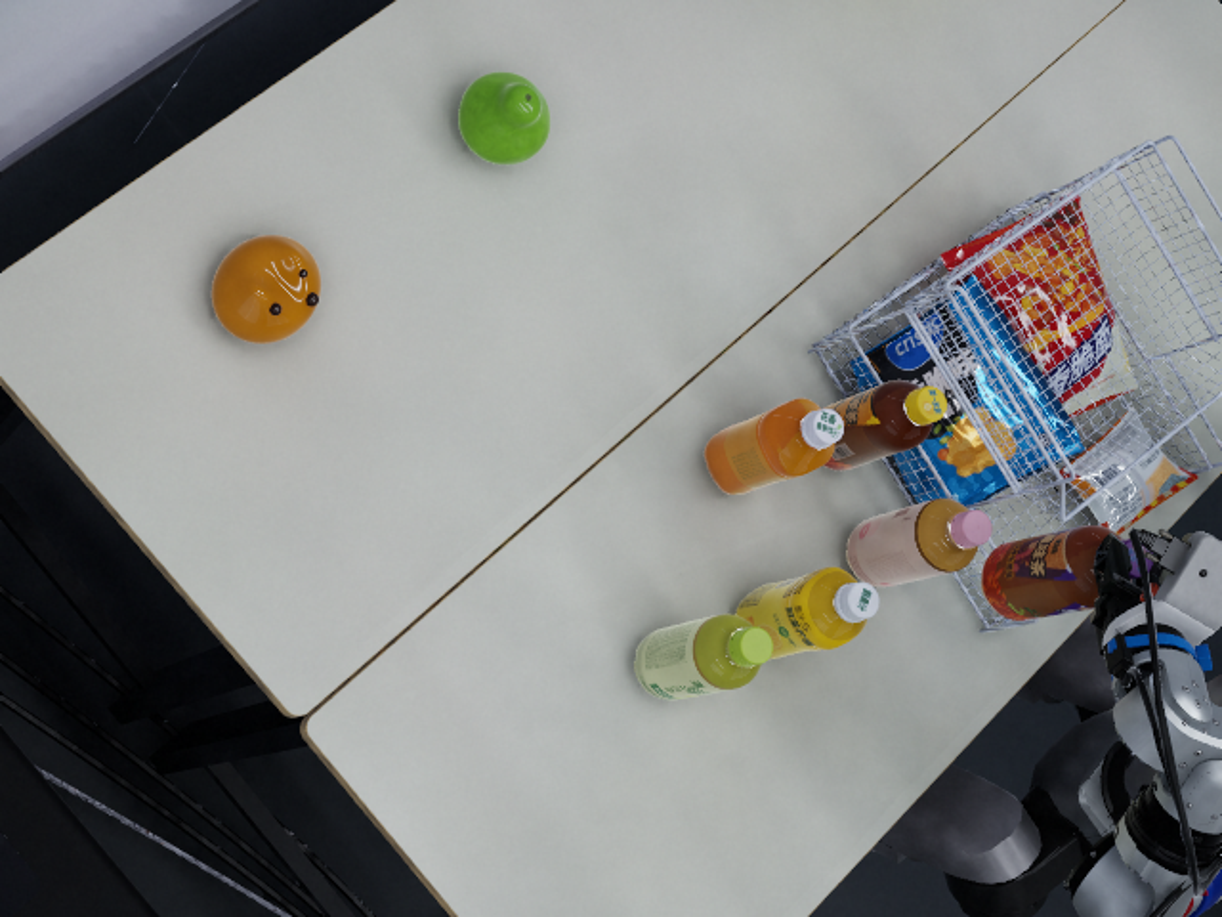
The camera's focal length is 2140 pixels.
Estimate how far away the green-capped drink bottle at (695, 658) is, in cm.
167.7
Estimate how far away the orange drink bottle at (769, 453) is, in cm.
171.2
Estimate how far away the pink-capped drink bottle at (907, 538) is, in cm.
178.3
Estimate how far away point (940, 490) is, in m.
1.861
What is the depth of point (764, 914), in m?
1.762
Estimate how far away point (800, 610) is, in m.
1.686
